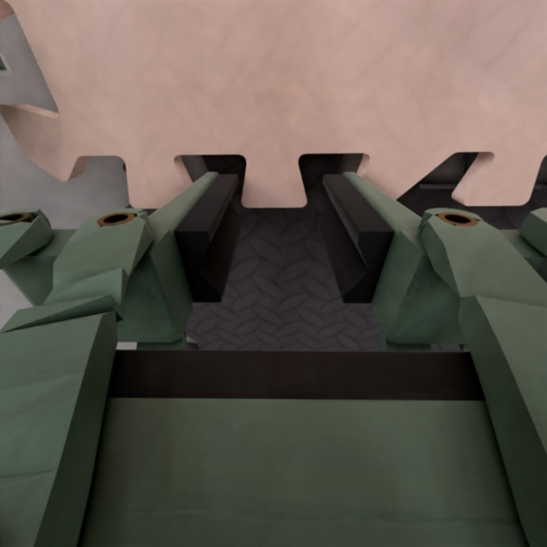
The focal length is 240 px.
- pixel (102, 21) observed depth: 7 centimetres
- farther item, pixel (486, 533) vs pixel (307, 222): pixel (307, 222)
- camera depth of pixel (246, 174): 9 centimetres
- distance camera to pixel (136, 72): 7 centimetres
